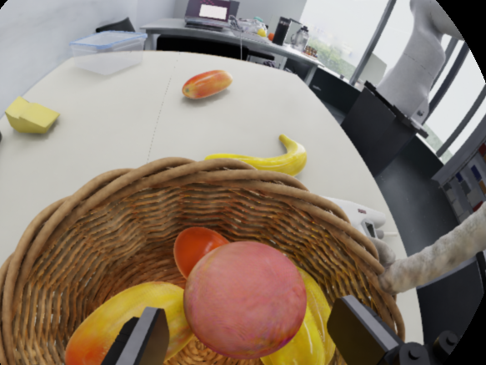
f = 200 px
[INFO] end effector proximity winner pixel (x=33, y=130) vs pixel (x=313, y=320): pixel (x=313, y=320)
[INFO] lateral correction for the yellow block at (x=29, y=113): left
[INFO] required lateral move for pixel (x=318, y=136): right
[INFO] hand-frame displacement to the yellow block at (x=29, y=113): left: 30.4 cm, then up: 15.4 cm, then forward: 12.8 cm
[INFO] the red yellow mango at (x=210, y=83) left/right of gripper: left
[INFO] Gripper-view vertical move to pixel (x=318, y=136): up
